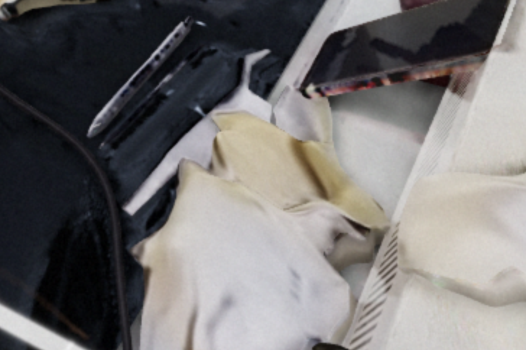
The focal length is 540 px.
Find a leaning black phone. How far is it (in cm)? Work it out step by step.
Location: (385, 57)
Endpoints: (303, 79), (501, 23)
Size in pixels = sqrt((501 - 303)^2 + (79 - 23)^2) = 206 px
Actual size: about 15.1 cm
Depth = focal length * actual size / size in pixels = 540 * 15.1 / 206 = 39.6 cm
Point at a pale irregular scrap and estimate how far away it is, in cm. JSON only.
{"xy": [190, 142], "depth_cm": 40.5}
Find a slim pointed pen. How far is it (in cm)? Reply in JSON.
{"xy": [133, 87], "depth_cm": 41.2}
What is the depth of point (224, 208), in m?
0.36
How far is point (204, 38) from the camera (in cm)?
45.2
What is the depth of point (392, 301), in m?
0.27
